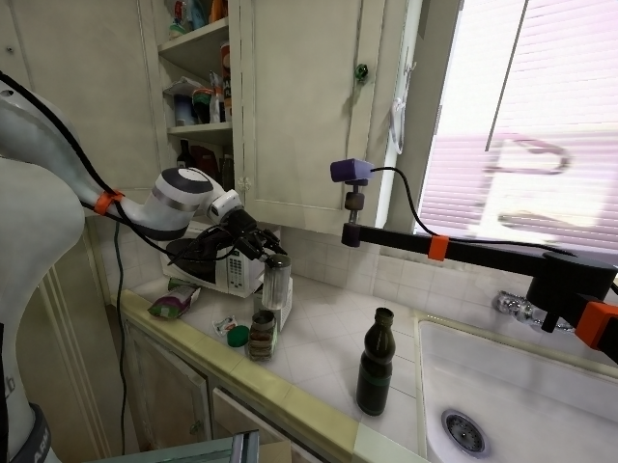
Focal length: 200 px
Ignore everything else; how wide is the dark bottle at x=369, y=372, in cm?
Approximately 6.3 cm.
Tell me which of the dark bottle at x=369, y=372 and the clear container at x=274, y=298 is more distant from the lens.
The clear container.
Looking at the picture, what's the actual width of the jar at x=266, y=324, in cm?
Approximately 7.9 cm.
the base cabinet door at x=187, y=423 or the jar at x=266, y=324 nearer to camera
The jar.
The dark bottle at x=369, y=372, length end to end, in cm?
Approximately 23.5 cm.
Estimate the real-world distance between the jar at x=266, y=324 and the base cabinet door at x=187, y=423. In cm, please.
Approximately 56.7 cm.
